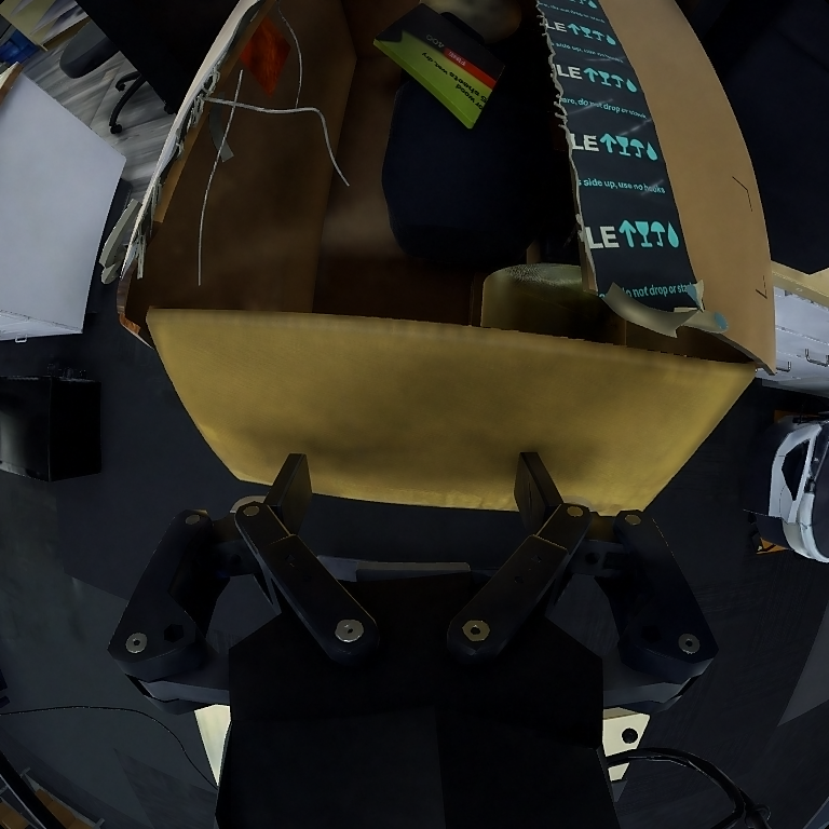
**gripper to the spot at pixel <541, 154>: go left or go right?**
Right.

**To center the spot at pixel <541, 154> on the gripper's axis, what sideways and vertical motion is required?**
Right: 8.5 centimeters and up: 15.7 centimeters.

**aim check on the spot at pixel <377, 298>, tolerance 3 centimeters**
No.

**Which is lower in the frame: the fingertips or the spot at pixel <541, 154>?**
The fingertips.

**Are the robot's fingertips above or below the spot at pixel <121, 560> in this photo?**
Above.

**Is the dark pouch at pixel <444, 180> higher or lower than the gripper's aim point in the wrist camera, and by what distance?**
Up: 13.3 centimeters.

